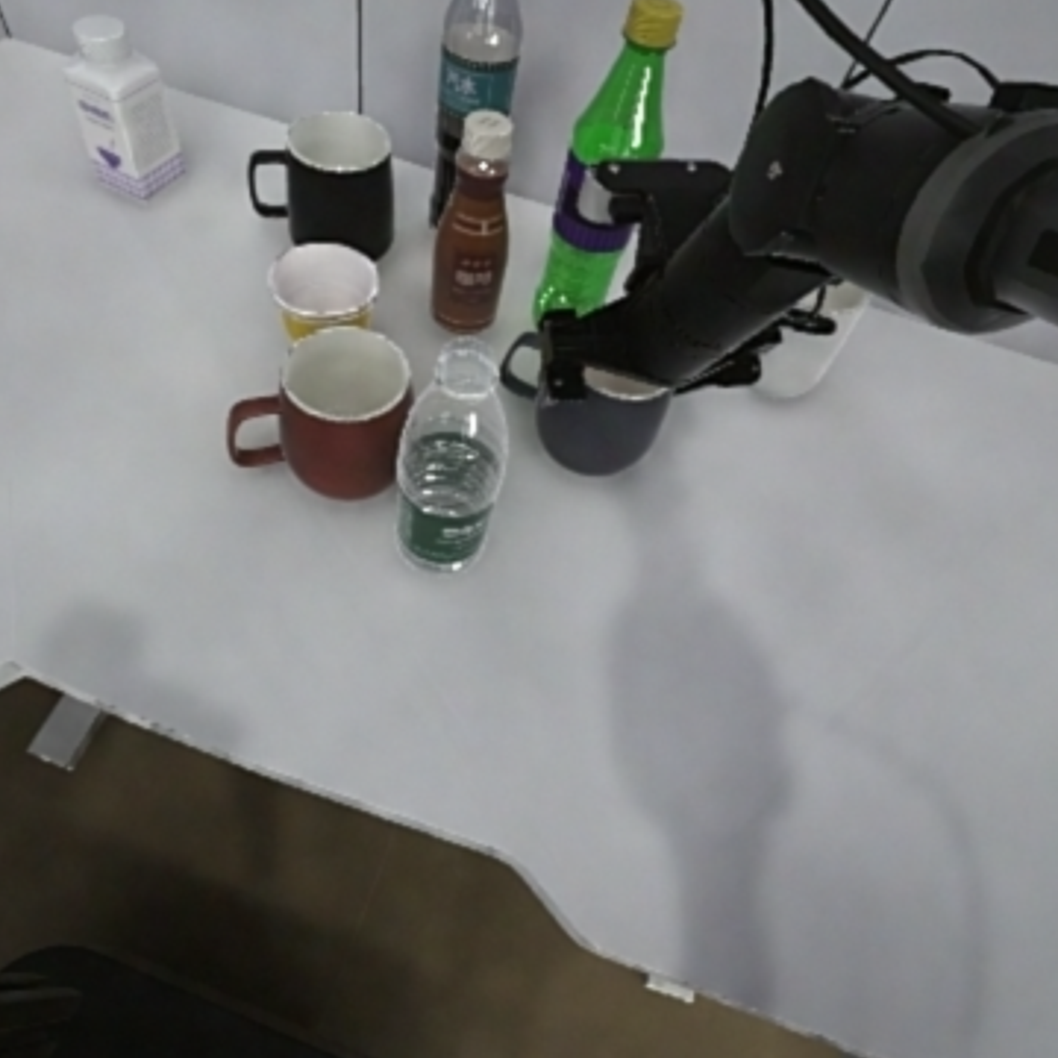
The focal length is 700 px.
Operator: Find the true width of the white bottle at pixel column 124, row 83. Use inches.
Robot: 2.9
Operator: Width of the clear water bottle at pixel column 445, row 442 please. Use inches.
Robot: 2.2
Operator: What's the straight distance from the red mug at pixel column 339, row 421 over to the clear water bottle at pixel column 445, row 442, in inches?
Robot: 3.6
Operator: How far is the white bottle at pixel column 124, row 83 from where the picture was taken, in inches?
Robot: 21.7
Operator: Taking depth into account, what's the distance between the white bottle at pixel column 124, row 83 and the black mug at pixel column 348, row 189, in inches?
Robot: 7.7
